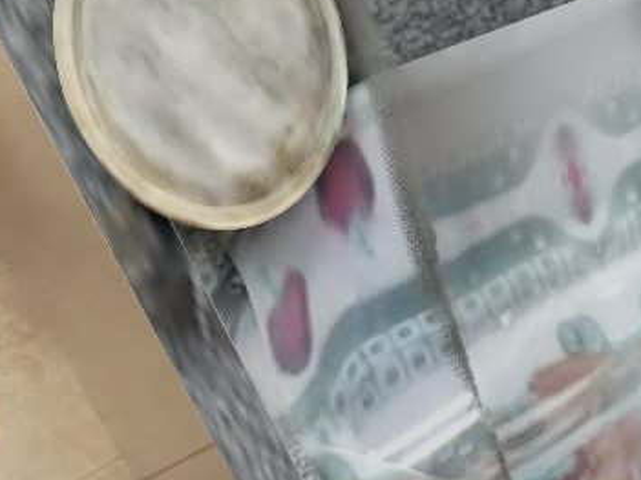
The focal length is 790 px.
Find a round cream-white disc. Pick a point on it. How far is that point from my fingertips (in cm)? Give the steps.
Where the fingertips would meet: pixel (324, 416), depth ≈ 10.2 cm
Round cream-white disc: pixel (243, 128), depth ≈ 24.8 cm
Forward = object depth - fingertip depth = 24.8 - 10.2 = 14.6 cm
Right of the fingertips ≈ -3.8 cm
Down from the fingertips ≈ -6.7 cm
Distance = √(forward² + right² + down²) = √(14.6² + (-3.8)² + (-6.7)²) = 16.5 cm
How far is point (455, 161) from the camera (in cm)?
28.6
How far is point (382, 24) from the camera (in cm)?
26.3
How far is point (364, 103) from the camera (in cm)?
26.3
